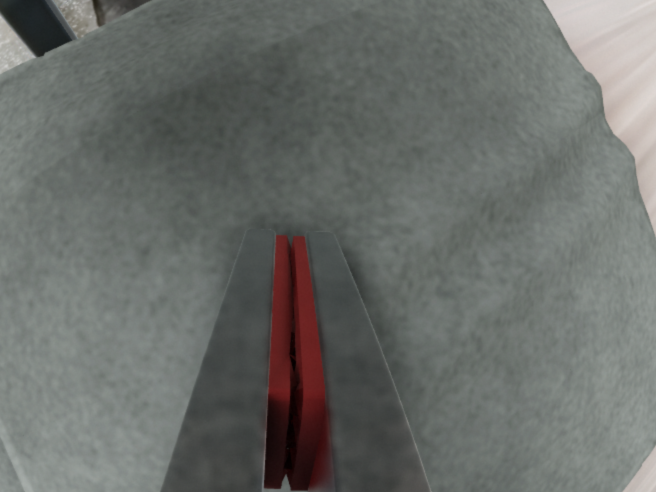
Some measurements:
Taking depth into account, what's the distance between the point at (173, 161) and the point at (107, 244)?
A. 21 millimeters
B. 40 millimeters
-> A
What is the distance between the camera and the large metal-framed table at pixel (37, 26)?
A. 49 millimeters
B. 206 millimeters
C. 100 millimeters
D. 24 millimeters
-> B
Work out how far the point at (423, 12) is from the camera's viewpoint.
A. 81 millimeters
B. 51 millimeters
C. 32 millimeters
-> A
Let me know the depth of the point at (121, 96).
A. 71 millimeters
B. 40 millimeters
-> A
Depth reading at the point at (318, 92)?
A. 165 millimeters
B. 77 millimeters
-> B
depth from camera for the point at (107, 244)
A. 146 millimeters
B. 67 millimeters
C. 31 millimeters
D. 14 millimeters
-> B
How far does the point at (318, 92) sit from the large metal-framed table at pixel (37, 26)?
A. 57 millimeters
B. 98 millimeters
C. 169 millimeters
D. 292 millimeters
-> D
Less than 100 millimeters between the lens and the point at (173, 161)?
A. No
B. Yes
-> B
